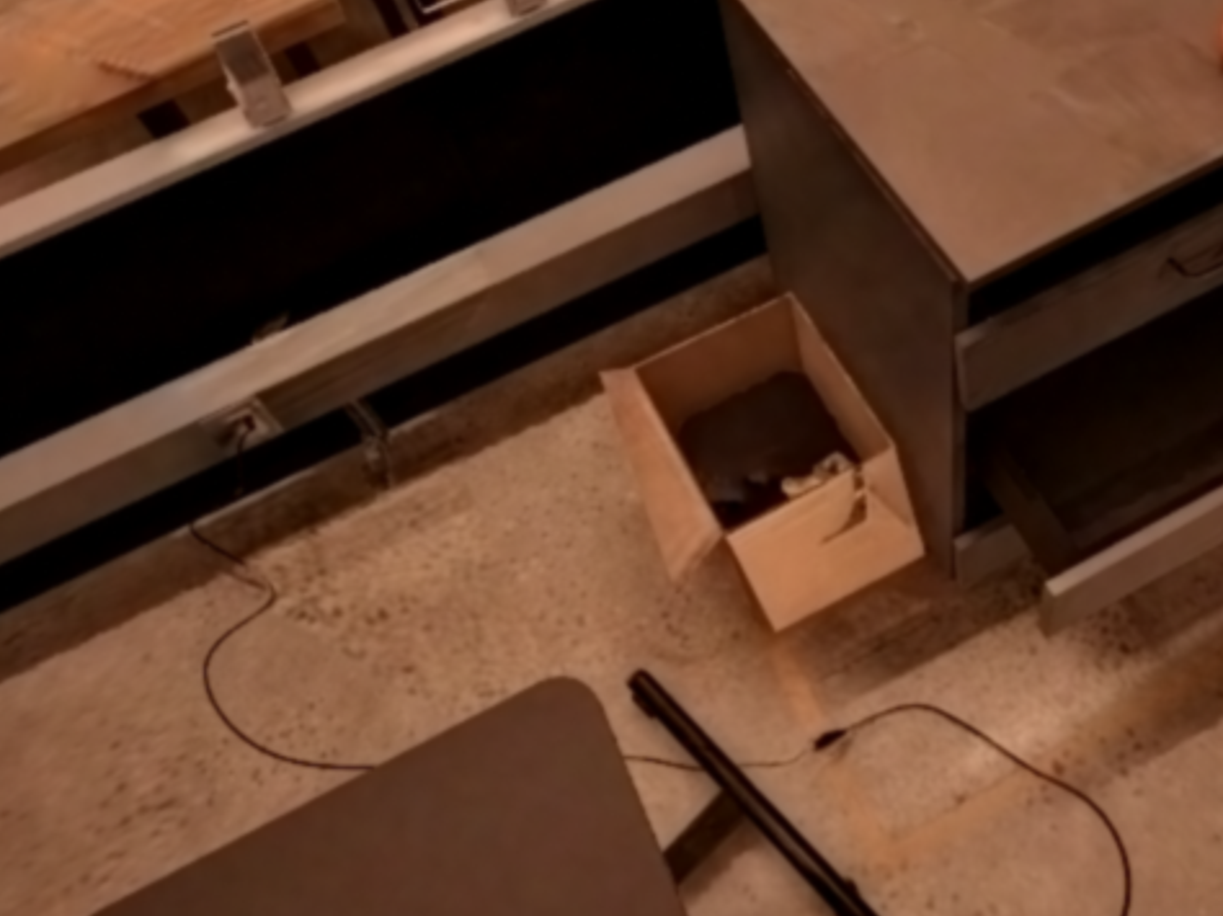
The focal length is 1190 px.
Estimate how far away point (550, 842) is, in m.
1.115
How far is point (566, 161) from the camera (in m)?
1.838
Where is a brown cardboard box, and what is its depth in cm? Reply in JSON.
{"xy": [646, 403], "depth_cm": 172.9}
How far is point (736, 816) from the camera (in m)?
1.633
